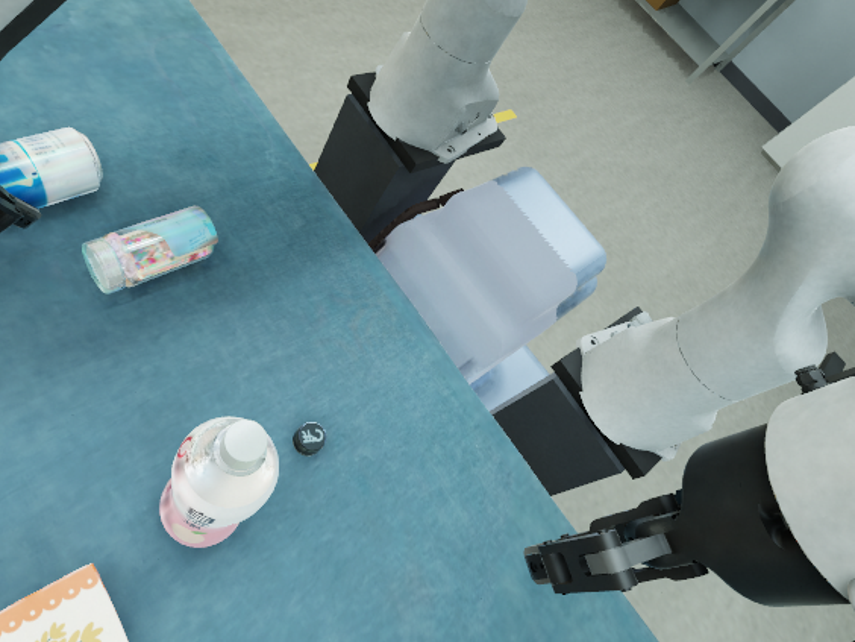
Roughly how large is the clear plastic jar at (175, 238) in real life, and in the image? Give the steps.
True span ≈ 9.8 cm
Endpoints: (118, 260), (212, 224)
Apparent span = √((212 − 118)² + (260 − 224)²) = 101 px
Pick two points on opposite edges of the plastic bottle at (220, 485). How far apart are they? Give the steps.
True span ≈ 6.4 cm
Endpoints: (180, 445), (250, 515)
Apparent span = √((250 − 180)² + (515 − 445)²) = 99 px
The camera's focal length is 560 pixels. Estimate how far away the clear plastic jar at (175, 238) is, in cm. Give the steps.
Depth = focal length × true span / apparent span = 560 × 9.8 / 101 = 54.3 cm
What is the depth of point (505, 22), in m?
0.665
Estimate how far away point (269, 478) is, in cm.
35.6
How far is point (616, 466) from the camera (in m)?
0.704
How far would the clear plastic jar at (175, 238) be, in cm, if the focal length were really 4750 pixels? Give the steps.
Depth = focal length × true span / apparent span = 4750 × 9.8 / 101 = 460.9 cm
